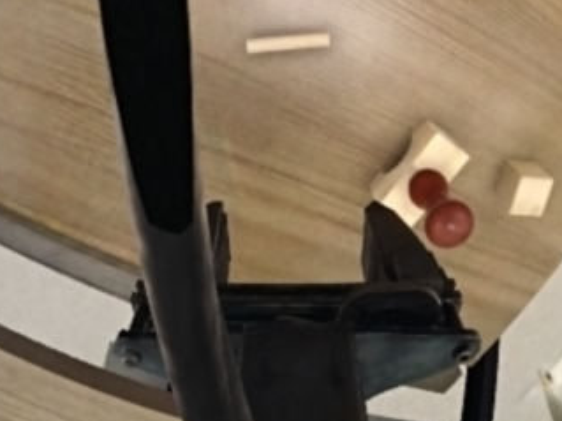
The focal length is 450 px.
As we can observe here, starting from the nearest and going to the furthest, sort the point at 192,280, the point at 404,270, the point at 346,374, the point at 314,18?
1. the point at 192,280
2. the point at 346,374
3. the point at 404,270
4. the point at 314,18

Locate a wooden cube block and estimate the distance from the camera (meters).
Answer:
(518, 192), 0.276 meters

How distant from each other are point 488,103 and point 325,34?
4.76 inches

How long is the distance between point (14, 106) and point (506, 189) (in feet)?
1.149

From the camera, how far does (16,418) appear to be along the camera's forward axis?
24.3cm

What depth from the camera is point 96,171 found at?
0.301 meters

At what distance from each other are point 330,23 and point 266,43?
4.0 cm

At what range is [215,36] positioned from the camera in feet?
0.839

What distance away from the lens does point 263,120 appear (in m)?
0.283

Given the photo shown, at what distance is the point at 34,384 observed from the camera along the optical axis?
0.726ft

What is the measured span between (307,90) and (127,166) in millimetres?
267

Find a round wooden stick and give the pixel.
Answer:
[288, 41]

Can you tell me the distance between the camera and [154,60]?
18mm

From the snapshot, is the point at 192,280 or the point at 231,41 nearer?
the point at 192,280

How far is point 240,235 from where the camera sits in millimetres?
326

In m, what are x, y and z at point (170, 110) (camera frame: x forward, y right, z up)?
(0.019, -0.005, 0.004)

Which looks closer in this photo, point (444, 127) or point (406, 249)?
point (406, 249)

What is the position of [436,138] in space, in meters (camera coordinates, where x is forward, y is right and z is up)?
(0.256, 0.092, 0.042)

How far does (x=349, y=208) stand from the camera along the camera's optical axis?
1.034 ft
